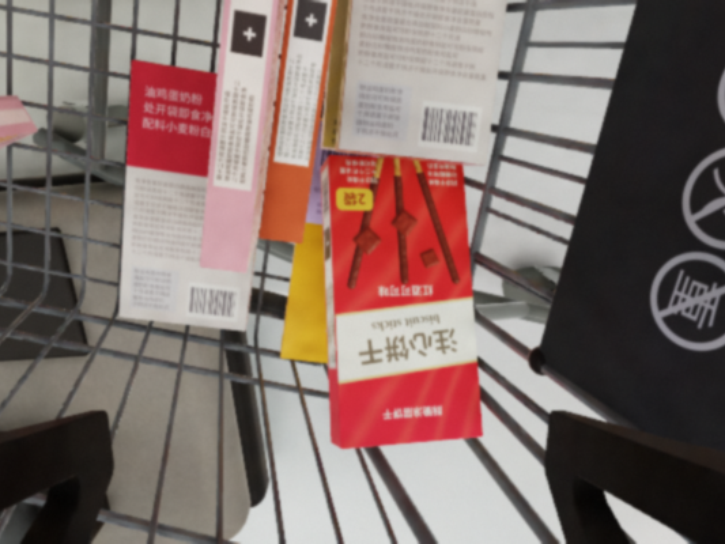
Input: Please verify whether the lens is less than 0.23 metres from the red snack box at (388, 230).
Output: no
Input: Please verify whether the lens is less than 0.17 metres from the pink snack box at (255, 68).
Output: no
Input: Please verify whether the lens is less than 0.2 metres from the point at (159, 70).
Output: no
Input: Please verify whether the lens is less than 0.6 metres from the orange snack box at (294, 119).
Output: yes
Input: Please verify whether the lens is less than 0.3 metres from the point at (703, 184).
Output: yes
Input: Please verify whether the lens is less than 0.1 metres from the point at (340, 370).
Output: no
